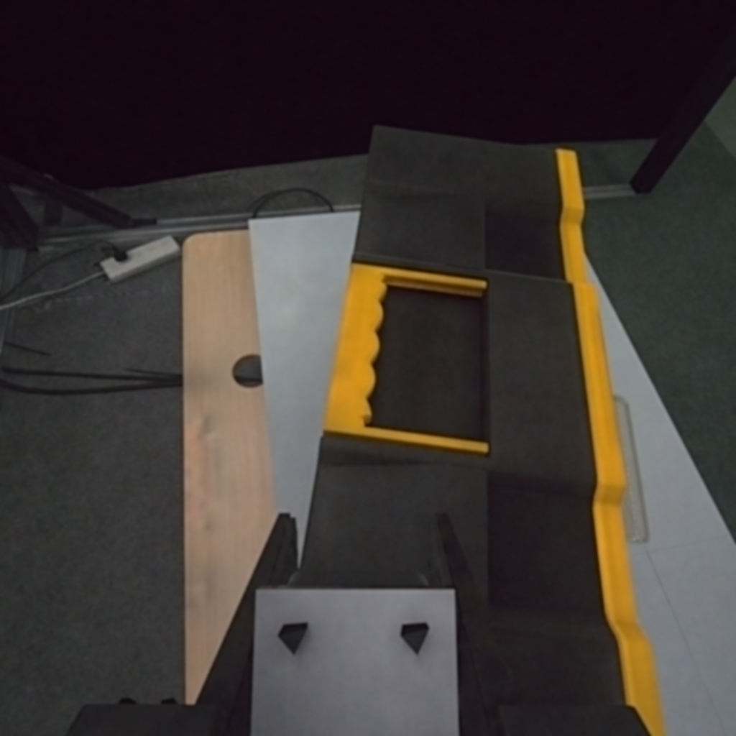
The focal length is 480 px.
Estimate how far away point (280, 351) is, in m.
0.613
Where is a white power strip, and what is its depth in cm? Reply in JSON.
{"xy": [165, 248], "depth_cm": 145.3}
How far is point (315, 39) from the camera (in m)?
1.341
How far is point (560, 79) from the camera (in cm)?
162.9
